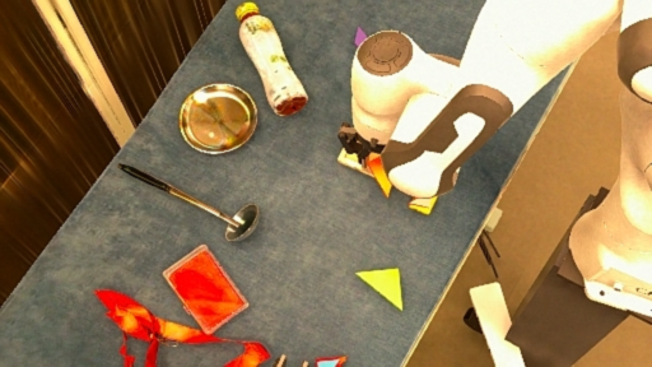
How far from the camera would you say the ladle at pixel column 240, row 223 is?
(A) 1.36 m
(B) 2.01 m
Answer: A
How far from the camera would you say the metal plate at pixel column 223, row 119 is?
(A) 1.45 m
(B) 3.08 m
Answer: A
How far from the camera would you say point column 526, row 54 is?
(A) 0.82 m
(B) 0.42 m
Answer: A
How far from the camera would you say the red lanyard strap at pixel column 133, row 319 is?
(A) 3.00 m
(B) 1.97 m
(C) 1.29 m
(D) 0.85 m
Answer: C
